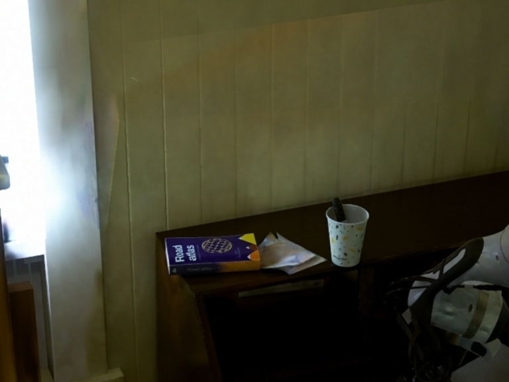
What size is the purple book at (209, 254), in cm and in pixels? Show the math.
True size ≈ 19.4 cm
Endpoints: (166, 257), (258, 251)
Size in the image = √((258 − 166)² + (257 − 251)²) = 92 px
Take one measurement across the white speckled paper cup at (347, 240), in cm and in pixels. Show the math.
True size ≈ 13.3 cm
Endpoints: (347, 204), (347, 267)
Size in the image = 267 − 204 = 63 px
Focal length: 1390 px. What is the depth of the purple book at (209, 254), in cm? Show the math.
Distance = focal length × true size / size in the image = 1390 × 19.4 / 92 = 293.1 cm
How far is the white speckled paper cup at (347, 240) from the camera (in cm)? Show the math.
Distance = focal length × true size / size in the image = 1390 × 13.3 / 63 = 293.4 cm
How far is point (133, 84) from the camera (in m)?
2.91
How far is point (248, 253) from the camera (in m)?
2.92
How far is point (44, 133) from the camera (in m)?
2.87
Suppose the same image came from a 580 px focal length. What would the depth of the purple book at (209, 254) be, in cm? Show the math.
Distance = focal length × true size / size in the image = 580 × 19.4 / 92 = 122.3 cm
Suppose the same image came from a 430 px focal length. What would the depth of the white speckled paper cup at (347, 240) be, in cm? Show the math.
Distance = focal length × true size / size in the image = 430 × 13.3 / 63 = 90.8 cm
